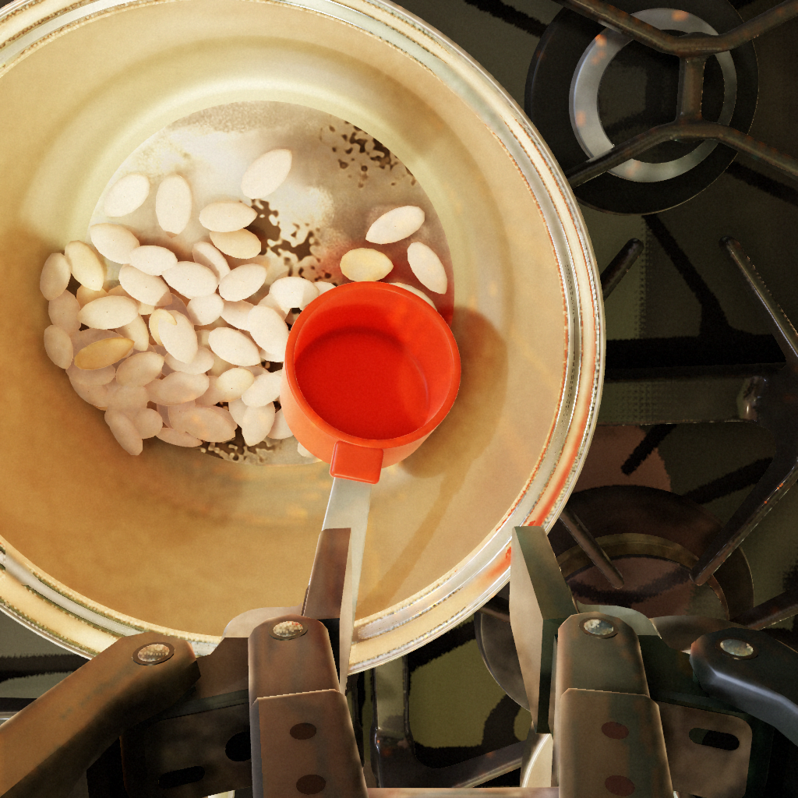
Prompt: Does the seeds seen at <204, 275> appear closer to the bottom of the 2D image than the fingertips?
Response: no

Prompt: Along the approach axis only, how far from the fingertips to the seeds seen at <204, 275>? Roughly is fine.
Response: 12 centimeters

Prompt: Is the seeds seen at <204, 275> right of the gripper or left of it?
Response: left

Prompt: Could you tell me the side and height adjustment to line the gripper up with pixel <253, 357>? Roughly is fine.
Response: 5 centimeters left, then 2 centimeters up

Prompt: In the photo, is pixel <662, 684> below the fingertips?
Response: yes

